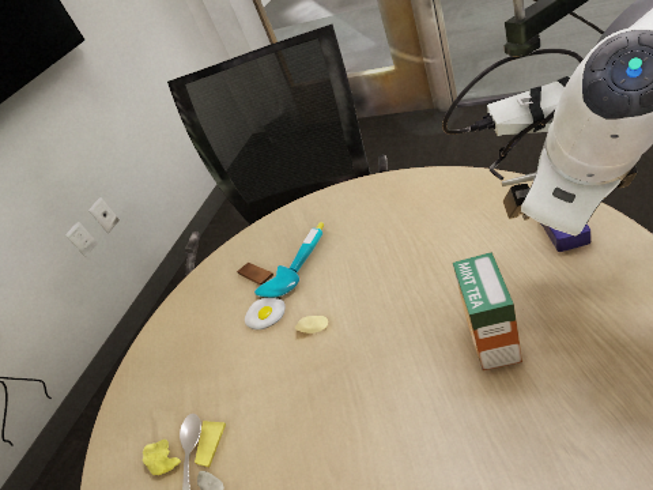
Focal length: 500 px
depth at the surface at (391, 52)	243 cm
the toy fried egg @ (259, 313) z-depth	87 cm
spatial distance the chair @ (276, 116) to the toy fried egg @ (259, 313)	65 cm
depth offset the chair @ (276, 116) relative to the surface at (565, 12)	80 cm
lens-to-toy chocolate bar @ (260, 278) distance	94 cm
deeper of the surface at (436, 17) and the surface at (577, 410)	The surface at (436, 17)
